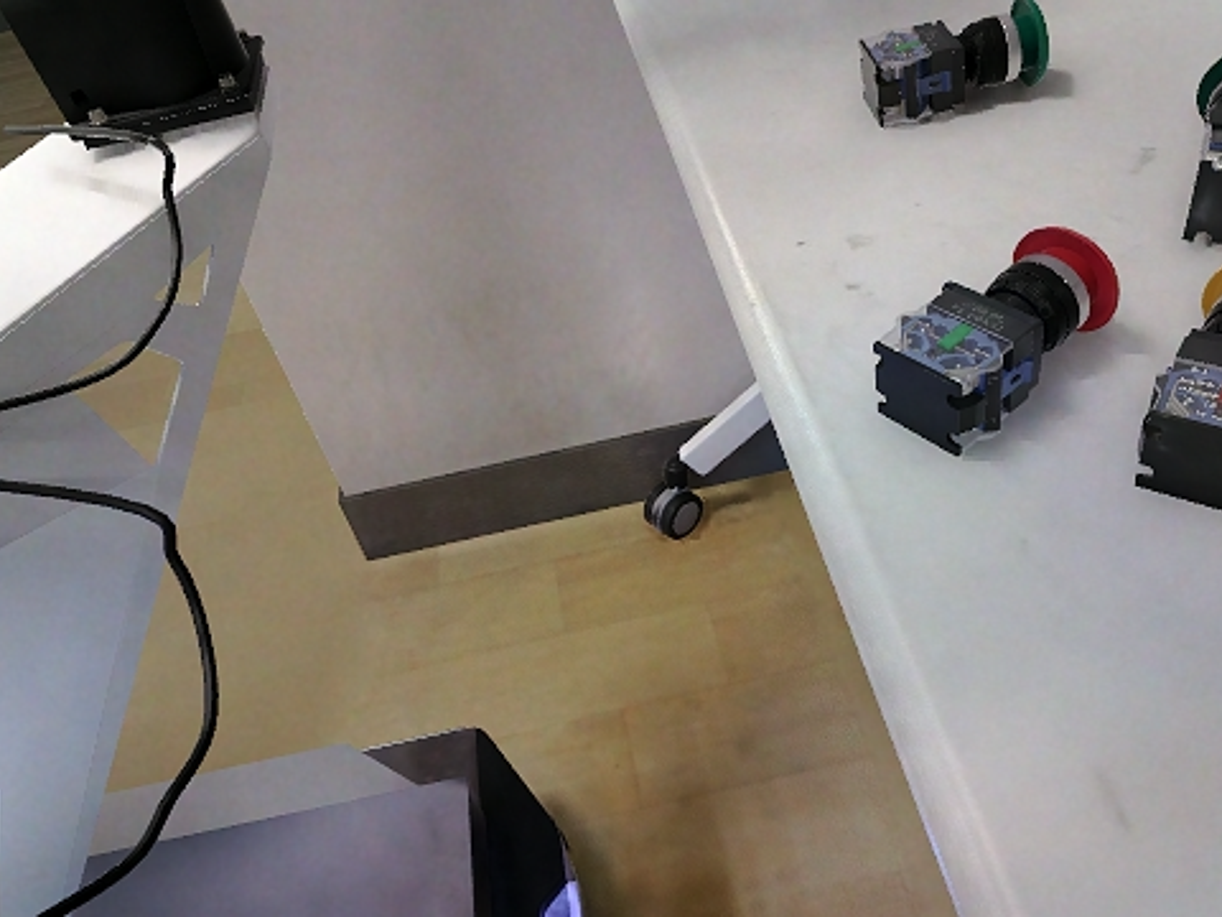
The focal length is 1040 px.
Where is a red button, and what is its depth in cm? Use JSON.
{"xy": [971, 362], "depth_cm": 30.2}
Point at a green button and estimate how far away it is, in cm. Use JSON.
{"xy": [894, 95], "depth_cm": 46.4}
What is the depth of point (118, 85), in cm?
53.2
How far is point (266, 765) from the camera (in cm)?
90.9
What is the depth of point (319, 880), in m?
0.81
